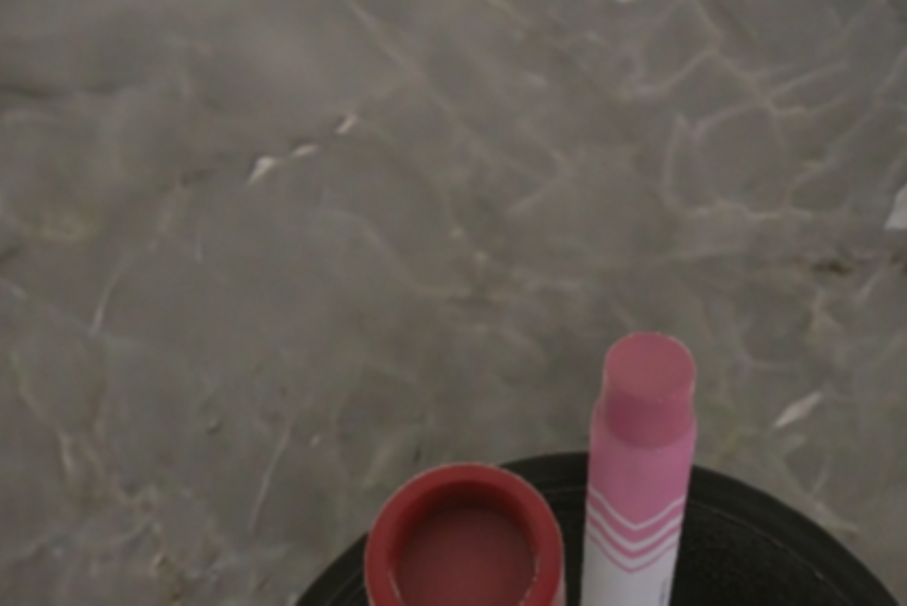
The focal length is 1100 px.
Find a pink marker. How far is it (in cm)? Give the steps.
Position in the image: (639, 559)
Opposite edges: (588, 467), (689, 473)
Apparent span = √((689 - 588)² + (473 - 467)²) = 101 px
True span ≈ 1.1 cm
Depth = focal length × true span / apparent span = 1100 × 1.1 / 101 = 12.0 cm
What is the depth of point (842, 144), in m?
0.254
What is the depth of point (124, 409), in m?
0.230
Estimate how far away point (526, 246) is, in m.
0.244
